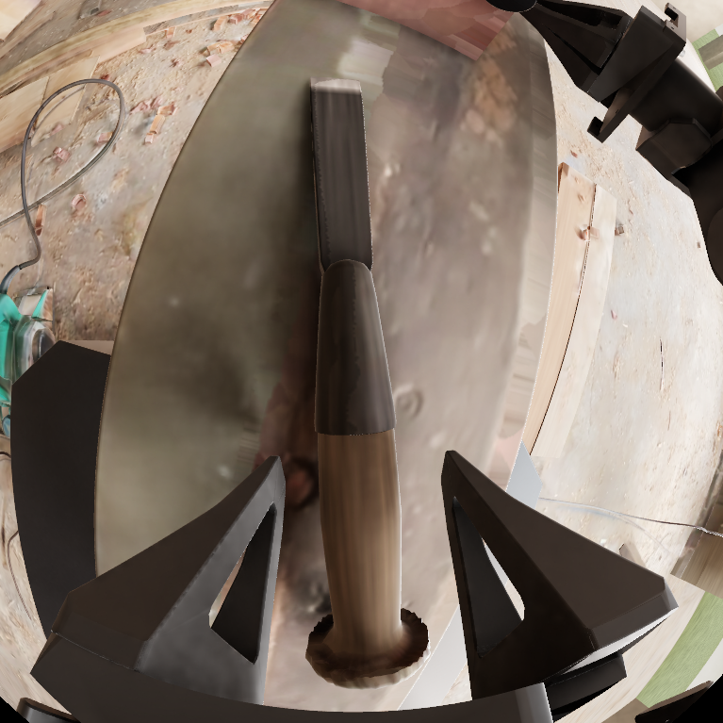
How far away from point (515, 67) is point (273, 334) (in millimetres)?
204

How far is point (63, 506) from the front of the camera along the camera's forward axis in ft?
0.81

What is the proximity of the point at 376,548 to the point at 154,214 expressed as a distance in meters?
0.14

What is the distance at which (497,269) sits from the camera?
13.7 cm

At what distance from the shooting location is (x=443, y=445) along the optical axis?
135 mm

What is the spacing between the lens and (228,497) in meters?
0.07

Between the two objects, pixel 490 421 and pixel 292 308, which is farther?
pixel 490 421

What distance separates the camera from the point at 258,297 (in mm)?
116

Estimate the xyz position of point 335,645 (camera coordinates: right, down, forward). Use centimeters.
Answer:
(-0.9, 10.7, 10.1)

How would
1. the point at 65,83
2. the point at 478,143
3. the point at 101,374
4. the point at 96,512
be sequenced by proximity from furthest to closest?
the point at 65,83 > the point at 101,374 > the point at 478,143 > the point at 96,512

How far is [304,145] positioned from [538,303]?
4.78 inches

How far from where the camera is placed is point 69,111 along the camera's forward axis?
1.148ft

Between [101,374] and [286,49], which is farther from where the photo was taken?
[101,374]

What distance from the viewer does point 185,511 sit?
0.11 m

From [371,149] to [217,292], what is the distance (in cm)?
8.3

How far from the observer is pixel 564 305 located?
0.53m

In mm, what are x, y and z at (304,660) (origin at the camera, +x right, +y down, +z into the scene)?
(-26, 150, 128)
